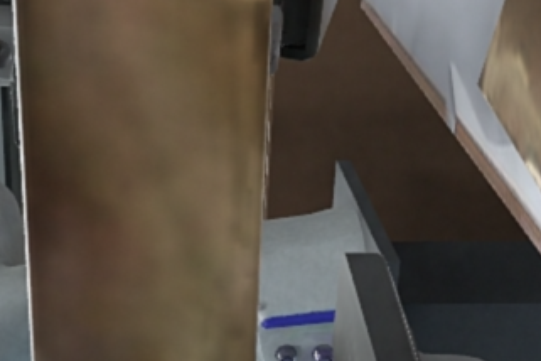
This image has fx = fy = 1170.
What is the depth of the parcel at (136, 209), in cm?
21.5
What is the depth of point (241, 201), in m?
0.22
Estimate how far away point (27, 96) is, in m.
0.21
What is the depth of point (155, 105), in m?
0.21
